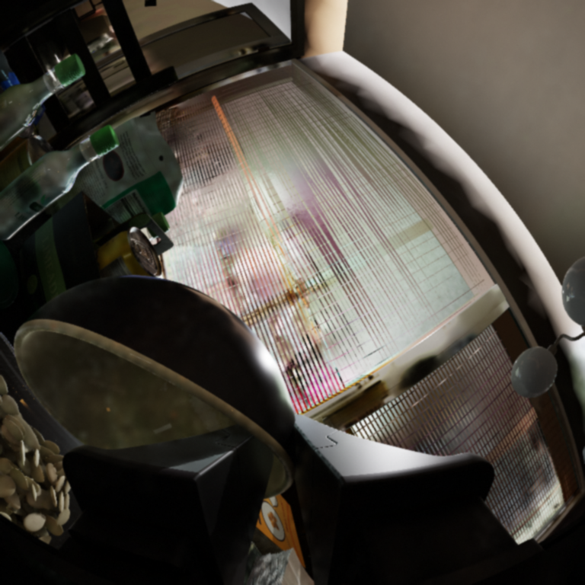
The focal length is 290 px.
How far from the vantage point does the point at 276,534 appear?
14.99 inches

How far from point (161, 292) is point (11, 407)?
14.9 centimetres

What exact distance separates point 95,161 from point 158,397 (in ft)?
1.084

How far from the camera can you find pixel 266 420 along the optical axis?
0.067 metres

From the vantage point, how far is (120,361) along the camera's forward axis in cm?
12.8

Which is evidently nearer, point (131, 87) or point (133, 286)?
point (133, 286)

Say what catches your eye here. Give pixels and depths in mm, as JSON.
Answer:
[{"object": "bowl", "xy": [158, 375], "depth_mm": 55}, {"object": "chair", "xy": [142, 86], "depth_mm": 577}, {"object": "green capped bottle", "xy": [58, 179], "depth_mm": 190}]

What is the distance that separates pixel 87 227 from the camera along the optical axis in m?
0.212

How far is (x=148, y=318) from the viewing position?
0.062 meters

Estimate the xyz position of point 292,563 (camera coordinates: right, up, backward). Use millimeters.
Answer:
(0, -348, -257)

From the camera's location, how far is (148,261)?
0.791 ft

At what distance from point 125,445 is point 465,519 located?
0.153 m

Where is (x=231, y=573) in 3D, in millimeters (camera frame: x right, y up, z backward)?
(-14, -62, -42)

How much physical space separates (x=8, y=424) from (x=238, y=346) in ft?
0.517

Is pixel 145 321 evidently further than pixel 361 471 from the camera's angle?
Yes

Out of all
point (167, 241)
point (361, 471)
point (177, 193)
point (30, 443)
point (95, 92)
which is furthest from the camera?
point (95, 92)

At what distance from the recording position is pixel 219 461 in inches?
1.76

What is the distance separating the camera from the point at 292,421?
0.084 metres
